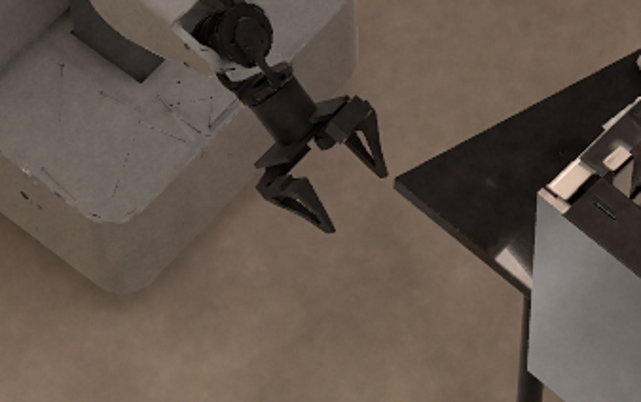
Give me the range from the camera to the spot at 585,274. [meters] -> About 3.0 m
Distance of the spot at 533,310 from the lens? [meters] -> About 3.2 m
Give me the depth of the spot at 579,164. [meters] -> About 3.0 m
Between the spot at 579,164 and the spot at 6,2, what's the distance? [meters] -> About 1.2 m
